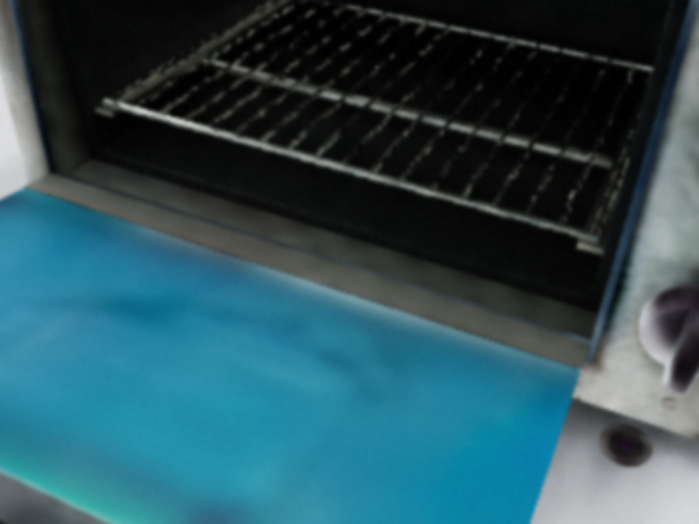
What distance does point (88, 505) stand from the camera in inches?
9.11

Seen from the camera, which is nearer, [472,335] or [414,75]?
[472,335]

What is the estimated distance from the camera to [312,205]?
382 mm

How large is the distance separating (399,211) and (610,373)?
131 mm

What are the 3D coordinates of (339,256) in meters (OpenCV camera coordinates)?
(-0.004, -0.003, 0.362)

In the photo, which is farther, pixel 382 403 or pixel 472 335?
pixel 472 335

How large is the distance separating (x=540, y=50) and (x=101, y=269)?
1.022 ft

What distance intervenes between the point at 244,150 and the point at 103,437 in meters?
0.208

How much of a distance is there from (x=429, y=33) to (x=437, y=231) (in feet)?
0.680

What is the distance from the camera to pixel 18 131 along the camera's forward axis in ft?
1.316

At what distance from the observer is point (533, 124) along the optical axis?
445 mm

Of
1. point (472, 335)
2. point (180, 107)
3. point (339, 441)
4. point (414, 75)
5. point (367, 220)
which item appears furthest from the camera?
point (414, 75)

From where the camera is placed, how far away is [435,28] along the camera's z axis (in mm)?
510

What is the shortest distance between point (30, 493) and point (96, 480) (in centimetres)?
9.2

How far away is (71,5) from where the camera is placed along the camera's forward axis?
374mm

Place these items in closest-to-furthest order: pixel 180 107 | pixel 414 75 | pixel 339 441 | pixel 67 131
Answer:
1. pixel 339 441
2. pixel 67 131
3. pixel 180 107
4. pixel 414 75

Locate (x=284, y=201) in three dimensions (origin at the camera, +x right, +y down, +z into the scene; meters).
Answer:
(-0.033, -0.031, 0.385)

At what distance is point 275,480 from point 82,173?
0.803 feet

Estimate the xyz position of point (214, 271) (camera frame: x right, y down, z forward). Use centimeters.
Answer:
(-5.9, 0.4, 33.7)

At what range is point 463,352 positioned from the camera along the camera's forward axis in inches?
11.74

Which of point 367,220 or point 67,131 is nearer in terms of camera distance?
point 367,220

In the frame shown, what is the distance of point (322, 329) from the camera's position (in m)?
0.307

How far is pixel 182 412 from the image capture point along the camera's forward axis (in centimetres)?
26.5
